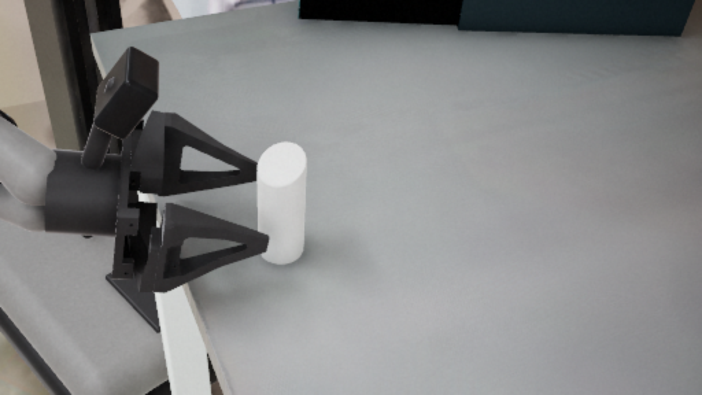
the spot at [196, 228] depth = 53 centimeters.
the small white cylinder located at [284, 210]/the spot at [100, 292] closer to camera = The small white cylinder located at [284, 210].
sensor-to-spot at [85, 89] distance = 122 centimeters.
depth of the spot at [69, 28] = 115 centimeters.
